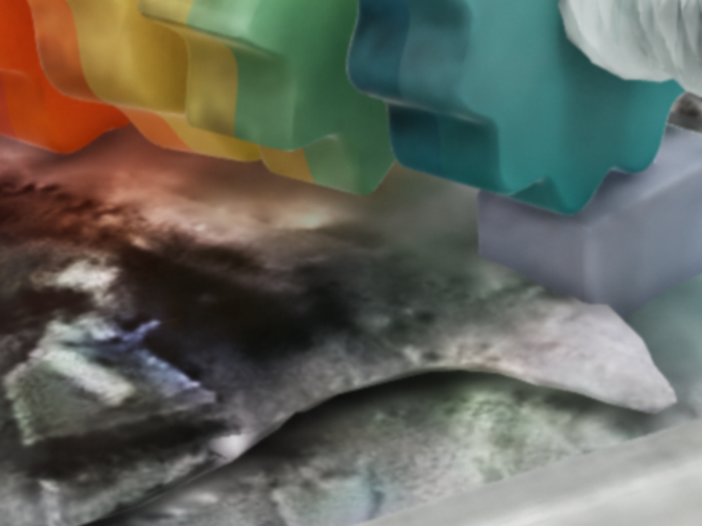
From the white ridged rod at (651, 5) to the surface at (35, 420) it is 14 centimetres.
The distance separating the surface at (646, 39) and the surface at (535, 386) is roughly 7 centimetres.
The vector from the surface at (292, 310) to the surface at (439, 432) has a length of 4 centimetres.
